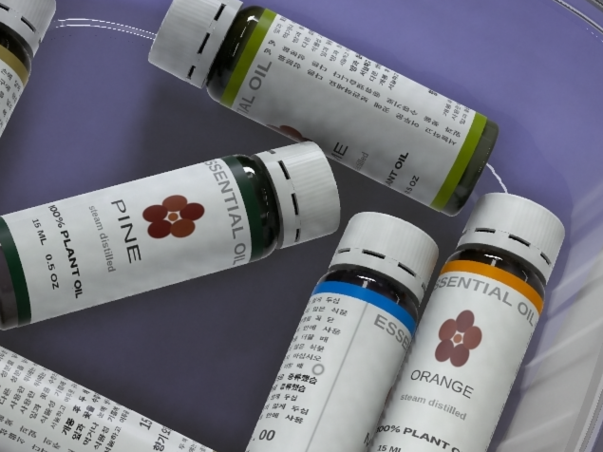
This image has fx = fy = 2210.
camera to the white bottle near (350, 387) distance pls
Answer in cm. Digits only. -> 46.3
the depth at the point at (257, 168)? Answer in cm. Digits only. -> 47.7
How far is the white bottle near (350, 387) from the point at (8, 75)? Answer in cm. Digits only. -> 10.0
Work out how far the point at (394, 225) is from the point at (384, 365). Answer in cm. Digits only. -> 3.1
